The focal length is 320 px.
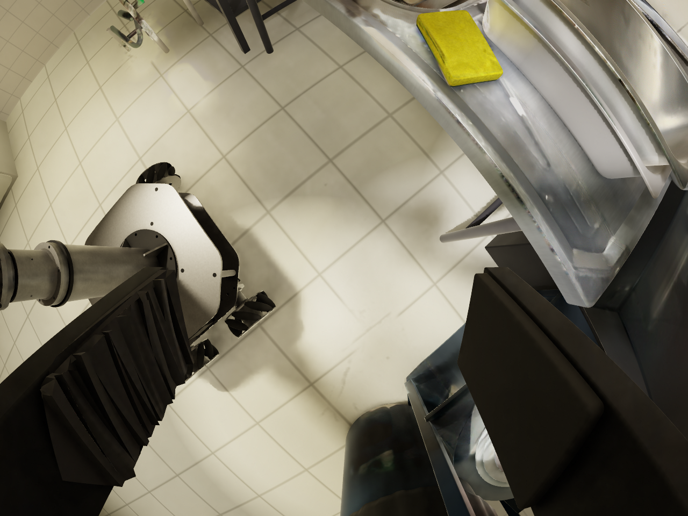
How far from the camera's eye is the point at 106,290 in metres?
0.63

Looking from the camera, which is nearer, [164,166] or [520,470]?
[520,470]

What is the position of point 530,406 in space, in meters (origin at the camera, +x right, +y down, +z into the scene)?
(0.031, 0.024, 0.042)

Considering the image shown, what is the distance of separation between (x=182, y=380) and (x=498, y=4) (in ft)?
1.41

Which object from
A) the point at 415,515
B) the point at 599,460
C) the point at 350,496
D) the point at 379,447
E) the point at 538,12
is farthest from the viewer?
the point at 379,447

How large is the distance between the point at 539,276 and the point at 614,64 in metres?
0.85

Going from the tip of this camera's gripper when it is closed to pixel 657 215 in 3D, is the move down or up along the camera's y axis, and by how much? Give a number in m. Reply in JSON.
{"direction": "up", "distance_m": 0.094}

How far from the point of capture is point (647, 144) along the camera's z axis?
0.691 feet

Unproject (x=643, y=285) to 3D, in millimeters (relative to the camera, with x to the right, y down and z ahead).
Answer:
(454, 41, 332)

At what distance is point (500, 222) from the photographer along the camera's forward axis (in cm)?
68.0

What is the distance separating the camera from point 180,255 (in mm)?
870

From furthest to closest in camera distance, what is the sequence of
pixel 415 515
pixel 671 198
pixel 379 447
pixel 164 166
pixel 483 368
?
pixel 164 166
pixel 379 447
pixel 415 515
pixel 671 198
pixel 483 368

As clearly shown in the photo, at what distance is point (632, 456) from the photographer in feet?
0.07

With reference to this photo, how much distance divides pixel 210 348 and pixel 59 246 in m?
0.70

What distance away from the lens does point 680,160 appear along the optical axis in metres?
0.20

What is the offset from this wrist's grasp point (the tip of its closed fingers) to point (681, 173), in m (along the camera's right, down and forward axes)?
(0.344, -0.100, 0.107)

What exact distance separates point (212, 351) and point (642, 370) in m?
1.22

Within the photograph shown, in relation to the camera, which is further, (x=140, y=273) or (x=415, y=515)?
(x=415, y=515)

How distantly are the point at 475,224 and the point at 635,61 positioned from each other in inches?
28.89

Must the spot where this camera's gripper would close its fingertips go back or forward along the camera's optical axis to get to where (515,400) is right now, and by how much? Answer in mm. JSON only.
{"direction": "back", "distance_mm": 28}

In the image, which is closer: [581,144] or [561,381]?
[561,381]

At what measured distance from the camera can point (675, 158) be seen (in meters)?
0.18

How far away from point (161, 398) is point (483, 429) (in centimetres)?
89.9

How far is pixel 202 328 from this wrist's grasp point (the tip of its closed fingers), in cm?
102.1

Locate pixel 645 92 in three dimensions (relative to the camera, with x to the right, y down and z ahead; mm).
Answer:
(414, -227, 254)

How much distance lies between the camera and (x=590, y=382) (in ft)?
0.10

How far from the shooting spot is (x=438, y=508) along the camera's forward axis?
0.52 m
